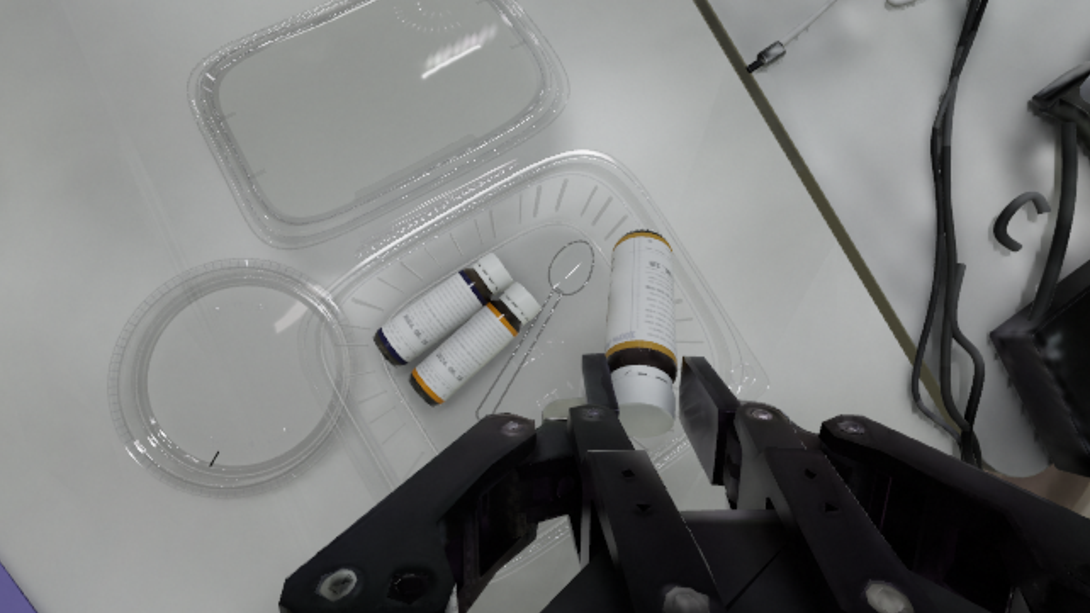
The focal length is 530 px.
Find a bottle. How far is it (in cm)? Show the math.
Position in the image: (450, 359)
Edge pixels: (419, 394), (511, 310)
Size in the image = sqrt((511 - 419)^2 + (394 - 310)^2) = 125 px
Actual size ≈ 6.4 cm
Depth = focal length * actual size / size in the image = 530 * 6.4 / 125 = 27.1 cm
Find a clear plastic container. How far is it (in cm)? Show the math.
Position in the image: (303, 167)
Edge pixels: (220, 172), (529, 18)
Size in the image = sqrt((529 - 220)^2 + (172 - 18)^2) = 345 px
Actual size ≈ 18.4 cm
Depth = focal length * actual size / size in the image = 530 * 18.4 / 345 = 28.3 cm
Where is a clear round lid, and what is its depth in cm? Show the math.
Position in the image: (235, 408)
Edge pixels: (208, 263), (229, 498)
Size in the image = sqrt((229 - 208)^2 + (498 - 263)^2) = 236 px
Actual size ≈ 12.3 cm
Depth = focal length * actual size / size in the image = 530 * 12.3 / 236 = 27.6 cm
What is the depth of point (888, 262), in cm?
34.2
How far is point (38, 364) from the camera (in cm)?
27.8
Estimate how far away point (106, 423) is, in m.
0.279
